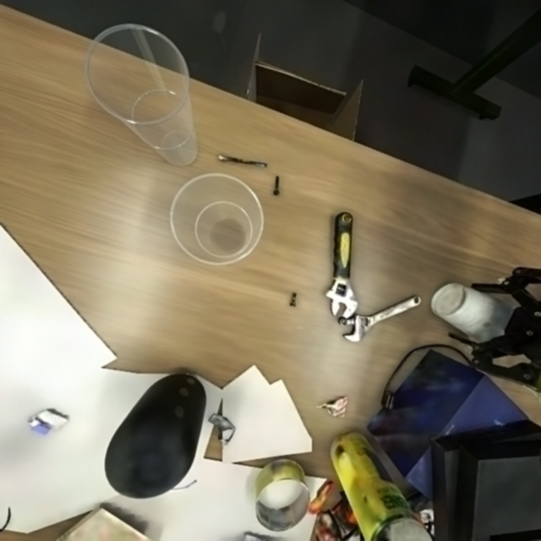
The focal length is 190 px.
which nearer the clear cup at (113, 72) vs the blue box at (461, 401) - the clear cup
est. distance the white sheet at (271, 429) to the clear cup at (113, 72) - 49.6 centimetres
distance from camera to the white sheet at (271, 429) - 31.2 centimetres
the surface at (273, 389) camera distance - 31.1 centimetres
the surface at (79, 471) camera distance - 27.8 centimetres
